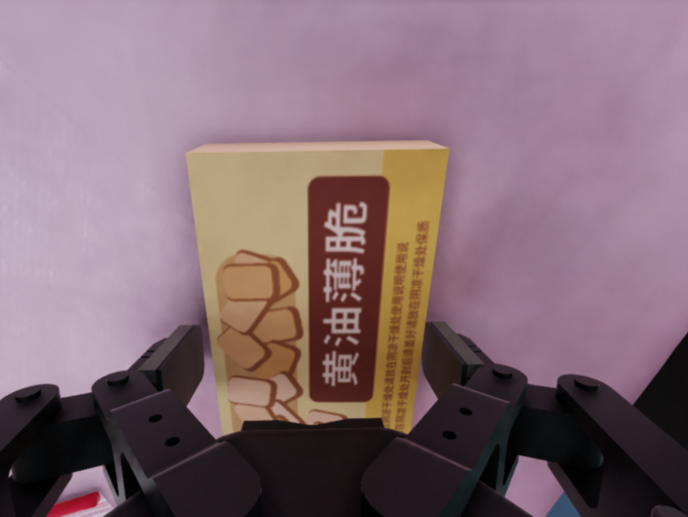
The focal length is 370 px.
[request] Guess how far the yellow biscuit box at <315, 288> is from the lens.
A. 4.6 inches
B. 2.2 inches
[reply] A
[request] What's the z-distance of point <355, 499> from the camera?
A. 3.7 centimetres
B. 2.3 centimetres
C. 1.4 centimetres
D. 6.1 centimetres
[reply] D
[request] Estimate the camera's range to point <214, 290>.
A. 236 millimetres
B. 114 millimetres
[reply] B
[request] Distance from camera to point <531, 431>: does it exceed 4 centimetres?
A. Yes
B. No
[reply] A
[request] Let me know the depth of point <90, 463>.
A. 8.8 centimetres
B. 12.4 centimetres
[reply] A
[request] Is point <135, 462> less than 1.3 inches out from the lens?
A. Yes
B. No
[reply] B
